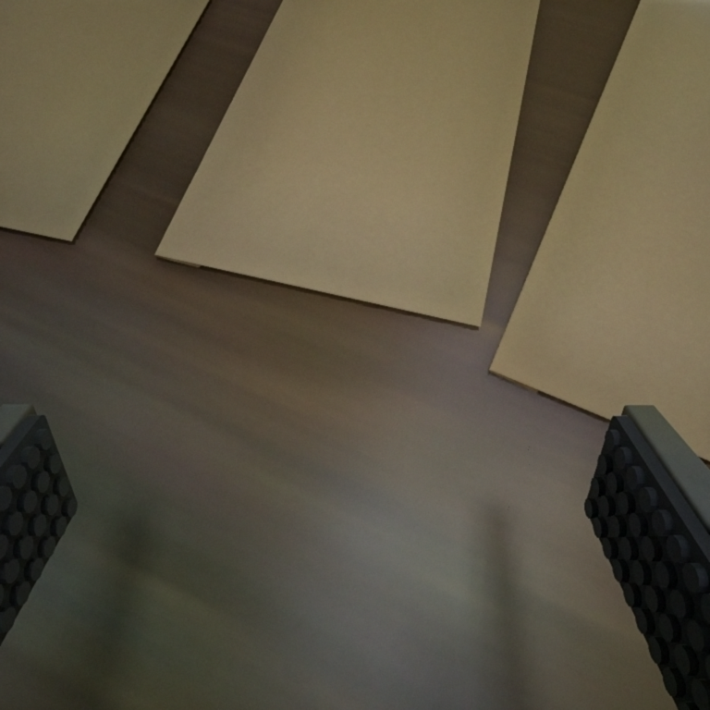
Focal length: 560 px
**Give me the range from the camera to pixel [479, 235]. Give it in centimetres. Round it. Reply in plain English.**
From the viewpoint of this photo, pixel [479, 235] is 18 cm away.

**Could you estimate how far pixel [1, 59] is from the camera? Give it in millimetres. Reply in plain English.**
The distance from the camera to pixel [1, 59] is 222 mm.

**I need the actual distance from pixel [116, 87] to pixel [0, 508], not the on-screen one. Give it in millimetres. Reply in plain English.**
Straight-line distance, pixel [116, 87] to pixel [0, 508]: 195 mm.

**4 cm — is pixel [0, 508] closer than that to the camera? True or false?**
false

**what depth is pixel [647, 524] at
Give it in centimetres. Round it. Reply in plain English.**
The estimated depth of pixel [647, 524] from the camera is 7 cm.

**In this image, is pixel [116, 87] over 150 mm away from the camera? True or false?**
true

